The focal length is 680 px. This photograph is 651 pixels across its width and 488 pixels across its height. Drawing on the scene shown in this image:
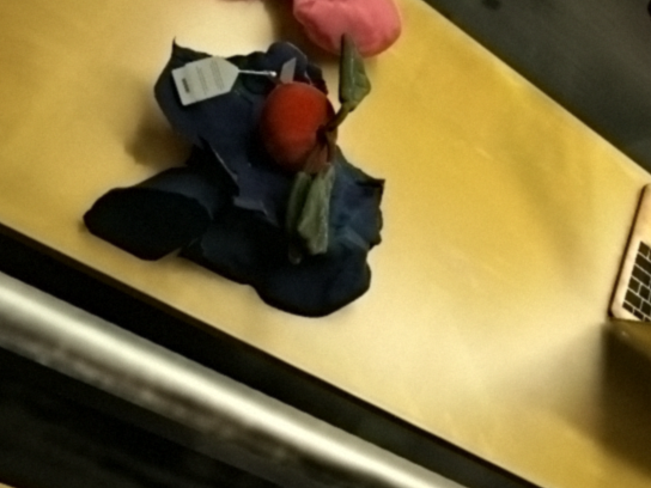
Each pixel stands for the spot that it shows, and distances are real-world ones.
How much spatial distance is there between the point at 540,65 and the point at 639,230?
1.21 meters

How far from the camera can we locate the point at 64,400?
1.23 meters

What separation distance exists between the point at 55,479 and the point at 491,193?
34.71 inches

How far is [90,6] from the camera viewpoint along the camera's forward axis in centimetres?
66.4

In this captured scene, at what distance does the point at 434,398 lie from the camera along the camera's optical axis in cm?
67.1

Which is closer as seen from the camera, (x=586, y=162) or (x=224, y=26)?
(x=224, y=26)

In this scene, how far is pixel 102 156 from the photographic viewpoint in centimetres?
62.8

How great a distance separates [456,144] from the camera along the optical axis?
771 mm

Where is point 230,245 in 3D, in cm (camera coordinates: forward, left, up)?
(61.2, 7.9, -0.3)

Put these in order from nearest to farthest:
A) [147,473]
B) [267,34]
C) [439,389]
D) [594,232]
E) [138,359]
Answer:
1. [138,359]
2. [439,389]
3. [267,34]
4. [594,232]
5. [147,473]

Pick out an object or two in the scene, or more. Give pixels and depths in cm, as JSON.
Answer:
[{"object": "red ball", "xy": [308, 129], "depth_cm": 60.2}]

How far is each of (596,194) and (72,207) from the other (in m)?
0.60

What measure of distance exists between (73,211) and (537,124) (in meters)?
0.53

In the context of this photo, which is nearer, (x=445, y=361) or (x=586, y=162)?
(x=445, y=361)

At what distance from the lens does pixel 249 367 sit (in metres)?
1.38

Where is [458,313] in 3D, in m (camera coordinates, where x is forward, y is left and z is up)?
(0.709, -0.143, -0.075)

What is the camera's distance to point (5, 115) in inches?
24.05

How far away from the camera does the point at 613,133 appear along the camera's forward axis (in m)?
1.95
